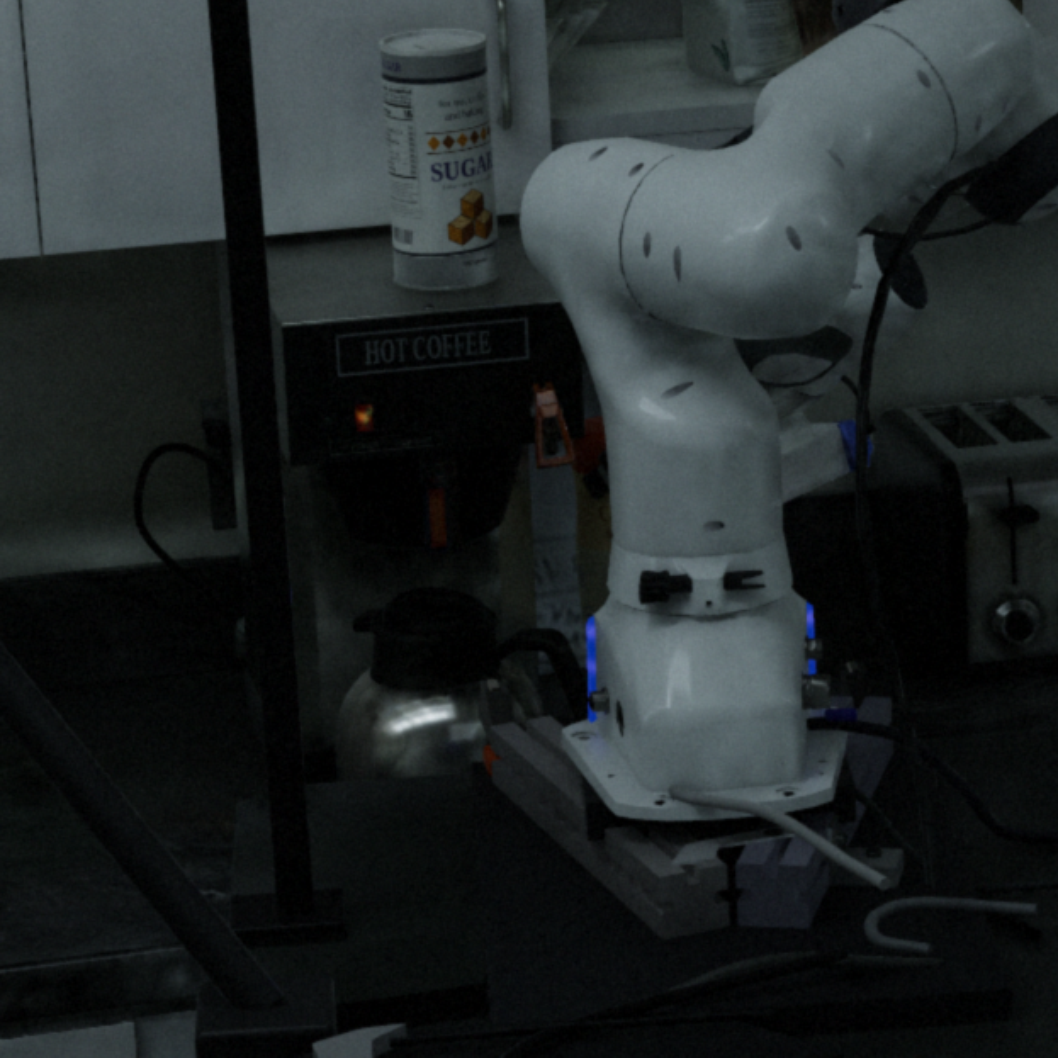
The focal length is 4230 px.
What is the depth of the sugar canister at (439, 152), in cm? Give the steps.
Real span ≈ 19.5 cm
Opposite edges: (432, 29), (447, 290)
Apparent span = √((447 - 432)² + (290 - 29)²) = 261 px
Depth = focal length · real span / apparent span = 4230 · 19.5 / 261 = 316.0 cm
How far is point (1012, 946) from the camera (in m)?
2.61
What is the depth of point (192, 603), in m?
3.65
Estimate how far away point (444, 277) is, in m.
3.12
